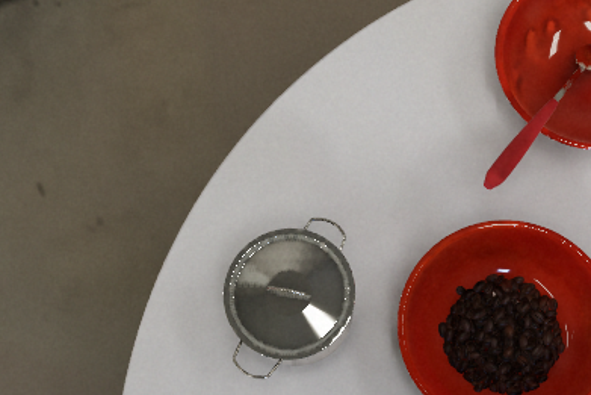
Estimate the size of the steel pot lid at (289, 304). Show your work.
Real size ≈ 10.0 cm
Edges: (289, 228), (289, 360)
Apparent size = 360 - 228 = 132 px
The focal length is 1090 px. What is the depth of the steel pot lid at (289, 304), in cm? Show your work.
Depth = focal length · real size / apparent size = 1090 · 10.0 / 132 = 82.6 cm
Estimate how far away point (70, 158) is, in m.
1.723
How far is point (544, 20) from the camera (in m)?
0.911
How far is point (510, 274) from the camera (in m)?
0.867
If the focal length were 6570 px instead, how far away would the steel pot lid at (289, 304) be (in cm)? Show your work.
Depth = focal length · real size / apparent size = 6570 · 10.0 / 132 = 497.7 cm
